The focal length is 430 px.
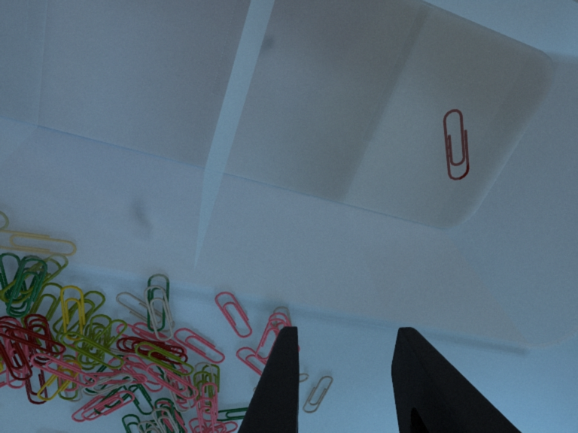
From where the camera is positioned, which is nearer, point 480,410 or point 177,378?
point 480,410

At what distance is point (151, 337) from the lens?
184 mm

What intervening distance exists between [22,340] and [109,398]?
49 mm

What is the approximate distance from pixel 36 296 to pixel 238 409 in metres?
0.112

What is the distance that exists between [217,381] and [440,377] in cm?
15.8

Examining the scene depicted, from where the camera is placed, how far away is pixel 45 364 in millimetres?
177

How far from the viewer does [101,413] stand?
201mm

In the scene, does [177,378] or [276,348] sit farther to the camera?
[177,378]

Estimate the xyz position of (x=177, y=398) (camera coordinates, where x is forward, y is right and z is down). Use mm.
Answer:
(200, -52, 85)

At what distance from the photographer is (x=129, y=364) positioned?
0.624 feet

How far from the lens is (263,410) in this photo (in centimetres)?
6.0

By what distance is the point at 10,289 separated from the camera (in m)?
0.165

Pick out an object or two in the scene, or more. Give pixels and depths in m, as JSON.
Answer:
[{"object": "red paper clip", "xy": [35, 346], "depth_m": 0.172}, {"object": "pink paper clip", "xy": [115, 407], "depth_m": 0.200}, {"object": "green paper clip", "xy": [11, 297], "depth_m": 0.157}]

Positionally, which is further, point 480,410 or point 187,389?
point 187,389

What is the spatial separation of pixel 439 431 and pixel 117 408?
17.8 cm

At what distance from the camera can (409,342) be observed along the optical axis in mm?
81

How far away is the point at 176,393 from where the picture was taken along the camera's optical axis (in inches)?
7.67

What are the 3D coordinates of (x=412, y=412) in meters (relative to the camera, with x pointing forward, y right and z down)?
(0.080, 0.023, 0.036)
